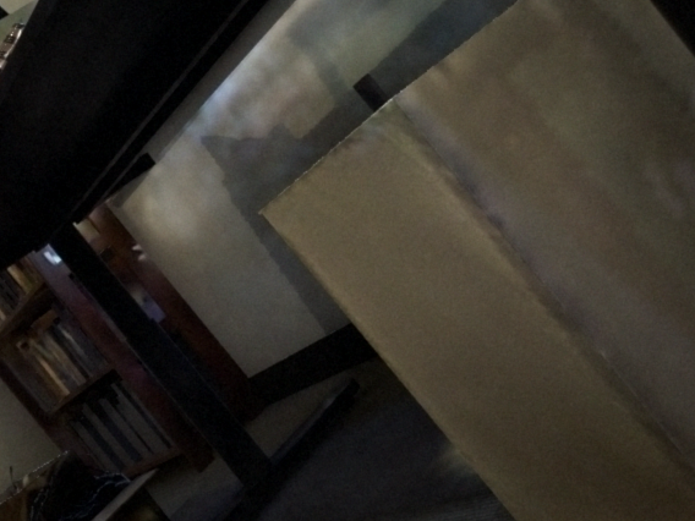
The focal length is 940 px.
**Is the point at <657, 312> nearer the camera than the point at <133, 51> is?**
Yes.

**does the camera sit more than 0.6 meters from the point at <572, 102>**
Yes.

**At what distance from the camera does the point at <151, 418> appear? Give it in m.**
2.71 meters.

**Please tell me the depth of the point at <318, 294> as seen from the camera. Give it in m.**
2.35 meters.

